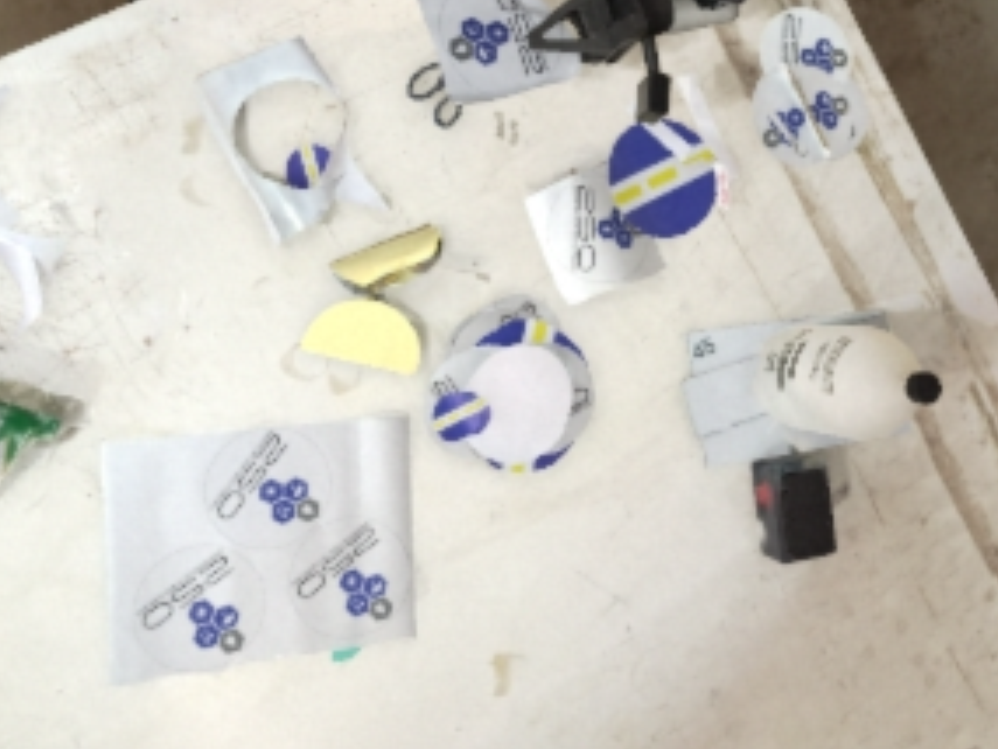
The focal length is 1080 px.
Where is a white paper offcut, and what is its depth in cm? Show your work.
Location: (271, 64)
Opposite edges: (251, 52), (320, 216)
Size in pixels = sqrt((320 - 251)**2 + (216 - 52)**2) = 178 px
Actual size ~ 18.2 cm
Depth = focal length * actual size / size in pixels = 1080 * 18.2 / 178 = 110.4 cm
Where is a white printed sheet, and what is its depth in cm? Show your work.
Location: (565, 236)
Opposite edges: (563, 178), (617, 286)
Size in pixels = sqrt((617 - 563)**2 + (286 - 178)**2) = 121 px
Actual size ~ 13.3 cm
Depth = focal length * actual size / size in pixels = 1080 * 13.3 / 121 = 118.7 cm
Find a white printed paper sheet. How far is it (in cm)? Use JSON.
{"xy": [484, 19], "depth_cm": 101.0}
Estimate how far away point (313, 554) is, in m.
1.090
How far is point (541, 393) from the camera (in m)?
1.161
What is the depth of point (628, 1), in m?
1.018
